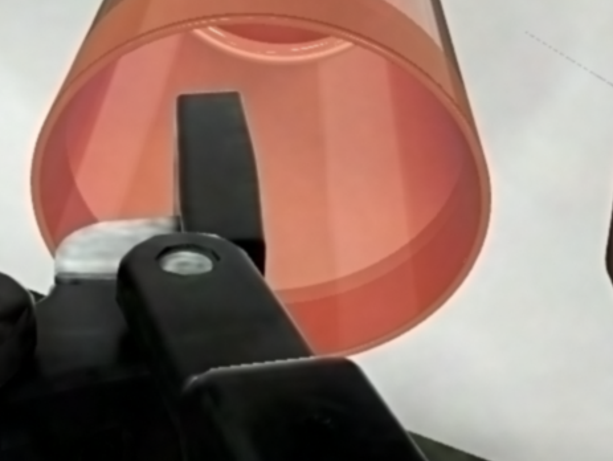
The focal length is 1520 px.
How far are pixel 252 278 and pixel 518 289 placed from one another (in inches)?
10.14

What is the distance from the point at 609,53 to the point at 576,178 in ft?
0.11

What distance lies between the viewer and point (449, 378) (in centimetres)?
39.6

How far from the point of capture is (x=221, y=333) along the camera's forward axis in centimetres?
11.5

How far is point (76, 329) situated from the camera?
4.95 inches

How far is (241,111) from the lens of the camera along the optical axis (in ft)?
0.52

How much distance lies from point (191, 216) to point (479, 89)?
204mm

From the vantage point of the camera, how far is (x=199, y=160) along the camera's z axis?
150 millimetres

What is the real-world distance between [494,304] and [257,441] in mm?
286

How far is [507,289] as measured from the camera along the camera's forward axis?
375 millimetres

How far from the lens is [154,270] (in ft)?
0.41

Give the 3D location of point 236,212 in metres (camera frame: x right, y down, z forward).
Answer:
(-0.006, -0.002, 0.140)

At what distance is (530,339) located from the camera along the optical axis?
0.39m

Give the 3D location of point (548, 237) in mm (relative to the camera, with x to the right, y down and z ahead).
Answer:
(57, 2, 363)

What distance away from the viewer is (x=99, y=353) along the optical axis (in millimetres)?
123

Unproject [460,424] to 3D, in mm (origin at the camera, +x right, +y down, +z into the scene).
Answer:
(40, 51, 408)
